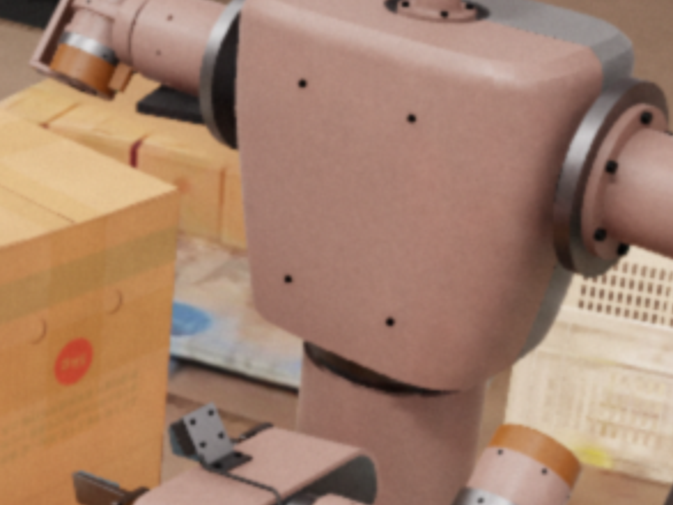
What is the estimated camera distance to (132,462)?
1144 mm

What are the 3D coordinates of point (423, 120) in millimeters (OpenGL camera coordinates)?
(69, 105, -1183)

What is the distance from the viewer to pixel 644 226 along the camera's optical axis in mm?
1165

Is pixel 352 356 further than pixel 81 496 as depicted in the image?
Yes

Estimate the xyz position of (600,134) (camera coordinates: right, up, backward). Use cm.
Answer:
(20.3, 9.1, -115.5)

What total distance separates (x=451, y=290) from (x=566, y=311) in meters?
1.467

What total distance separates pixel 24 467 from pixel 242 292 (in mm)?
1916

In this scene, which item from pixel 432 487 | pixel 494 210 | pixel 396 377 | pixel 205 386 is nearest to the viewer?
pixel 494 210

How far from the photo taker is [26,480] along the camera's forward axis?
105.7 centimetres

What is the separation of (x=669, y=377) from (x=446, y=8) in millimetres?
1544

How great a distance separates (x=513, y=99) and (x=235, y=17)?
0.315 metres

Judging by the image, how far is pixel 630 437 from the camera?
2858mm

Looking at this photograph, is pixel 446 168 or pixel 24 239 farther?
pixel 446 168

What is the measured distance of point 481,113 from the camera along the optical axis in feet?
3.791

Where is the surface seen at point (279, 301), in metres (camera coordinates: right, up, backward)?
(-0.052, -0.044, -1.342)

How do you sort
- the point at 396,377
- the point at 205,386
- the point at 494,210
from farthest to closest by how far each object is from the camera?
the point at 205,386 > the point at 396,377 > the point at 494,210

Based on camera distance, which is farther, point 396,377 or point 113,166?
point 396,377

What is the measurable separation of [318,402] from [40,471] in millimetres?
368

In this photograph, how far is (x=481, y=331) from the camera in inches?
49.07

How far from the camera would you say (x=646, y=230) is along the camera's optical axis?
45.91 inches

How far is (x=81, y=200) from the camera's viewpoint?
3.419ft

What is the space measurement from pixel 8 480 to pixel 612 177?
1.682 feet

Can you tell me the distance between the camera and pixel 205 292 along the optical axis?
294.1 cm
